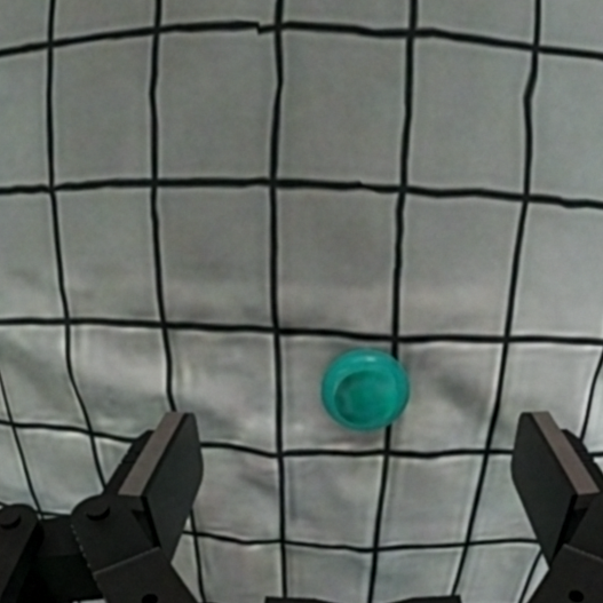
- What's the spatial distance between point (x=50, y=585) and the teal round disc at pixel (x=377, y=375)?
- 110mm
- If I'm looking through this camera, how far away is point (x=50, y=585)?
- 84mm
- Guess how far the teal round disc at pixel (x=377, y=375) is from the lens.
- 157mm
